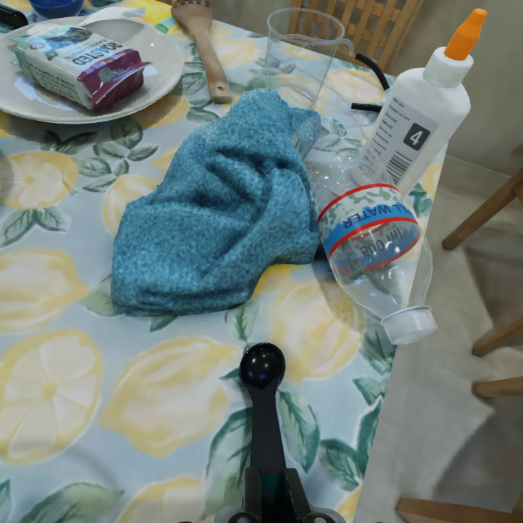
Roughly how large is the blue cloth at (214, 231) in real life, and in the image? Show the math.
True size ~ 15.0 cm
Edges: (212, 121), (216, 312)
Size in pixels = sqrt((216 - 212)**2 + (312 - 121)**2) = 191 px
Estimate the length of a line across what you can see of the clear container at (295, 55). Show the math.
True size ~ 7.0 cm
Edges: (267, 43), (328, 69)
Size in pixels = sqrt((328 - 267)**2 + (69 - 43)**2) = 66 px
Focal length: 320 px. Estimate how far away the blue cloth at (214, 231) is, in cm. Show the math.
Distance = focal length * true size / size in pixels = 320 * 15.0 / 191 = 25.1 cm
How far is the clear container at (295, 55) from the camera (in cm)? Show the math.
Distance = focal length * true size / size in pixels = 320 * 7.0 / 66 = 33.9 cm
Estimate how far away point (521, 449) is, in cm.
88.2
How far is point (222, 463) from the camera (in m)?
0.186
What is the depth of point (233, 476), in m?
0.183
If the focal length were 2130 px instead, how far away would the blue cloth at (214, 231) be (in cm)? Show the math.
Distance = focal length * true size / size in pixels = 2130 * 15.0 / 191 = 167.3 cm
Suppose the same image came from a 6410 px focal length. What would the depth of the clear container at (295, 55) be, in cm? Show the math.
Distance = focal length * true size / size in pixels = 6410 * 7.0 / 66 = 679.8 cm
